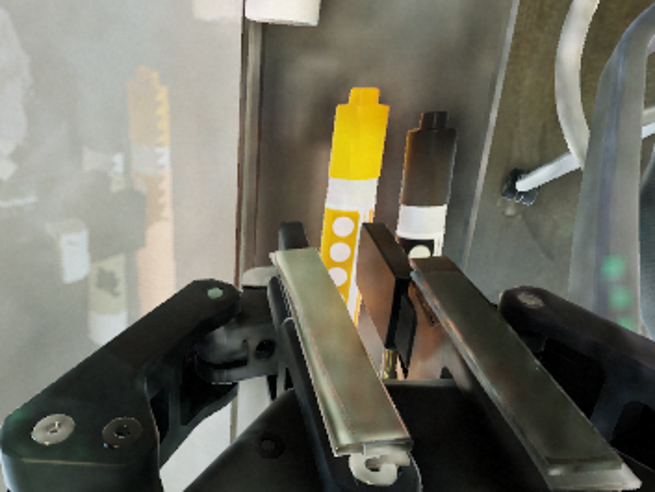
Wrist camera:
The distance between the lens and pixel (596, 47) is 95 cm.
Pixel (143, 478) has a depth from the camera of 8 cm.
The photo places pixel (305, 220) at a depth of 21 cm.
Pixel (483, 359) appears at a camera distance of 9 cm.
